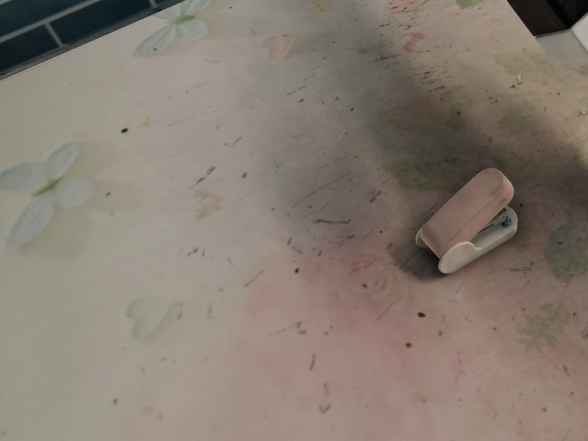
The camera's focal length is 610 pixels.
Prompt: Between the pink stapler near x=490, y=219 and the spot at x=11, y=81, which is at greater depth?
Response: the spot at x=11, y=81

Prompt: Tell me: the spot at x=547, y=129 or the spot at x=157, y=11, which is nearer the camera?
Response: the spot at x=547, y=129

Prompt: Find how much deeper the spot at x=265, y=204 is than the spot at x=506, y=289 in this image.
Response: around 90 millimeters

